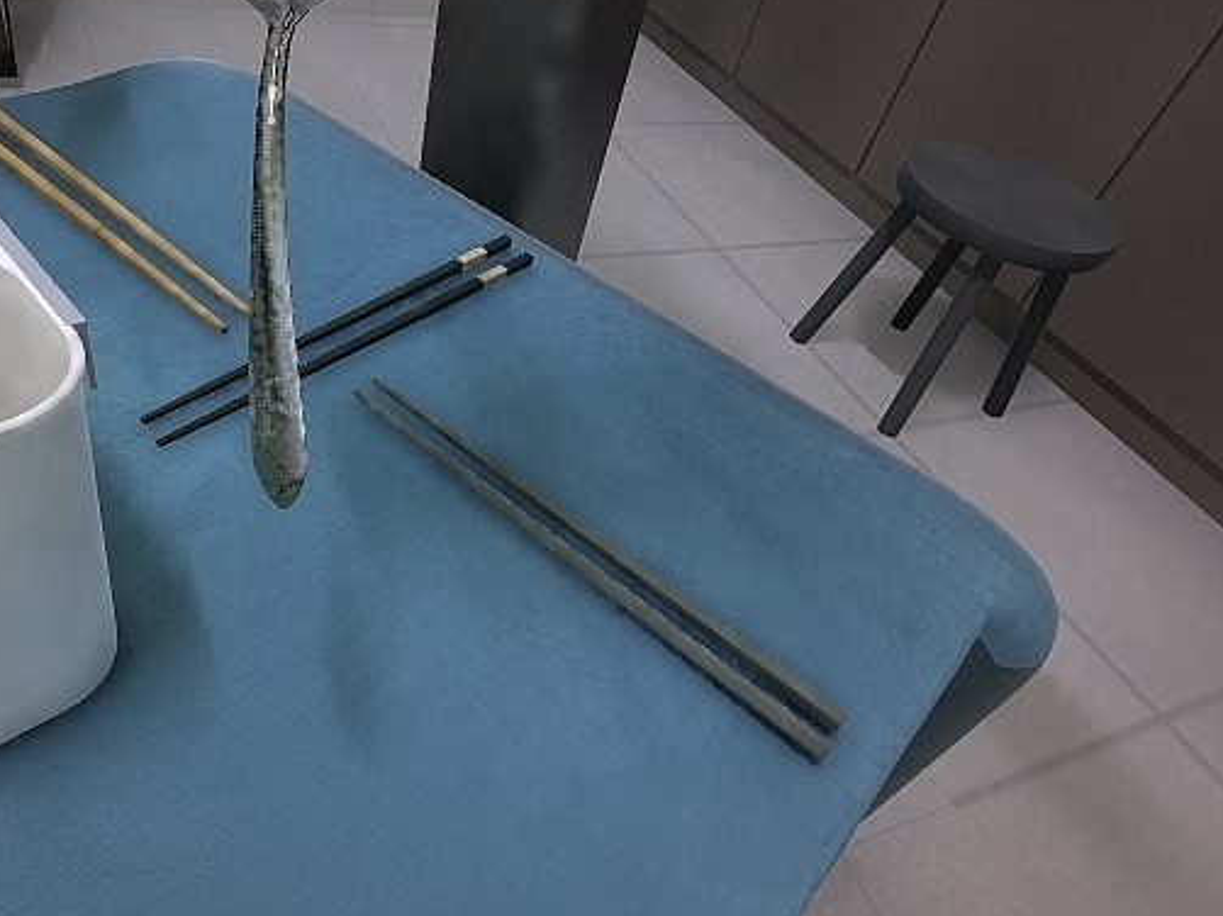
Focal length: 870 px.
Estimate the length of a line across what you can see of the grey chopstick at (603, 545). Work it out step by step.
Actual size: about 23.5 cm
Edges: (386, 382), (842, 724)
Size in the image = sqrt((842 - 386)^2 + (724 - 382)^2) = 570 px
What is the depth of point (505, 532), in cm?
35.8
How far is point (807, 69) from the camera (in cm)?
187.8
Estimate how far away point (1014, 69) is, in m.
1.477
